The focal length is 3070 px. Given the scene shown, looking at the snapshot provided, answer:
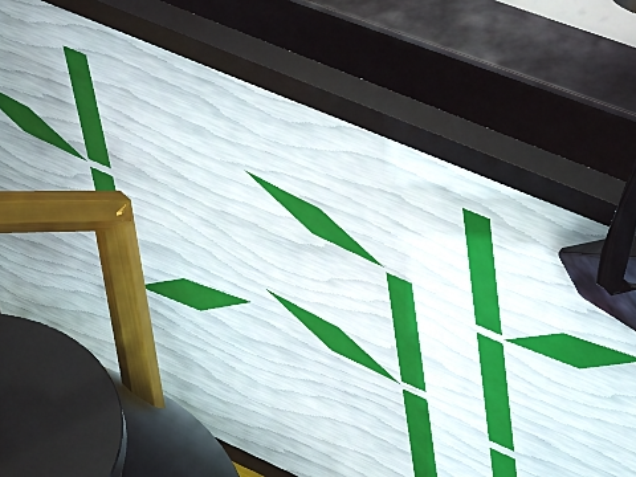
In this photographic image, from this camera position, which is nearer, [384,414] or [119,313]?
[119,313]

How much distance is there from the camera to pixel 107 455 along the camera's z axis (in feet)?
1.635

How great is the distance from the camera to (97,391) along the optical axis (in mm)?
509

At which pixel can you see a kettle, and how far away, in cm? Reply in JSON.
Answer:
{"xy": [175, 431], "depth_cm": 52.4}

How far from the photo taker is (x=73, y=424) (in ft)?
1.654

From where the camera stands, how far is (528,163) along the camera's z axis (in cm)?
53.3

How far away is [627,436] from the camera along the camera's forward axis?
0.564 m

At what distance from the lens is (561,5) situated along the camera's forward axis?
83.9 cm

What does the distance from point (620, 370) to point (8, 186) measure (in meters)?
0.154

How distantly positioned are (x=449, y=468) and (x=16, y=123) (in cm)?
11.3

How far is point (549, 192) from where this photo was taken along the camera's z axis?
0.532 meters

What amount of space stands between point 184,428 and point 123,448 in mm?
29

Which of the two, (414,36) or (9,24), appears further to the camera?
(414,36)

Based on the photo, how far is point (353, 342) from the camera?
600 mm

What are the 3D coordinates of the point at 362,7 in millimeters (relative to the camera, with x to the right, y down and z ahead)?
(12, -64, 845)

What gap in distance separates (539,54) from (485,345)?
0.260m

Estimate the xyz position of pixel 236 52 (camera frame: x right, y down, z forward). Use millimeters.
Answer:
(-15, -34, 563)

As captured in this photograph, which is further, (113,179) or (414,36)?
(414,36)
